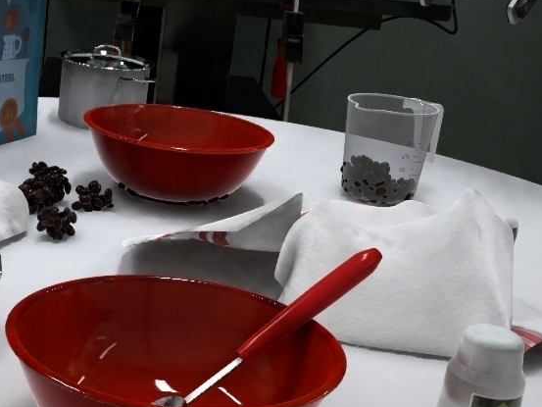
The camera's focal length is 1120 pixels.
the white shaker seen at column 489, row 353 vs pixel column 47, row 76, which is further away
Pixel column 47, row 76.
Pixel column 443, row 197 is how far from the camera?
Roughly 107.2 centimetres.
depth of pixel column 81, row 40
Roughly 253.3 centimetres.
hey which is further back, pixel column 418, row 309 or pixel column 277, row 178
Pixel column 277, row 178.
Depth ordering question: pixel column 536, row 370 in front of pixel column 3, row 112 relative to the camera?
Yes.
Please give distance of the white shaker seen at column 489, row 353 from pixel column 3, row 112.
Roughly 61.1 centimetres.
